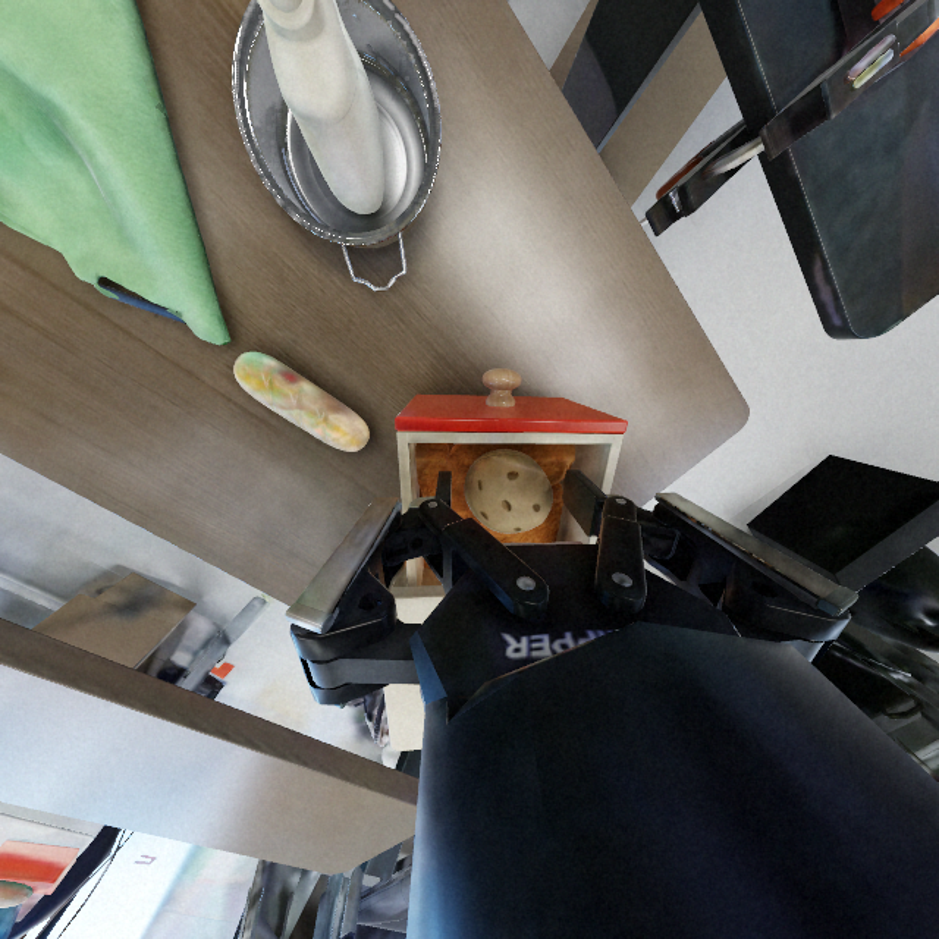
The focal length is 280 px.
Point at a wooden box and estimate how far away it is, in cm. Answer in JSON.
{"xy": [499, 407], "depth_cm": 16.6}
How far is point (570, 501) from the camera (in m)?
0.16
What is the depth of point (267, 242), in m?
0.18
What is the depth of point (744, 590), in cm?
7.7
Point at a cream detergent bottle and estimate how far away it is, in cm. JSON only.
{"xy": [335, 96], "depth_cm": 10.8}
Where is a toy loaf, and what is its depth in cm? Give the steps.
Position in the image: (276, 379)
Opposite edges: (288, 421), (313, 383)
Size in pixels = √((313 - 288)² + (421 - 383)²) = 45 px
True size ≈ 3.3 cm
Distance from the camera = focal length × true size / size in pixels = 280 × 3.3 / 45 = 20.5 cm
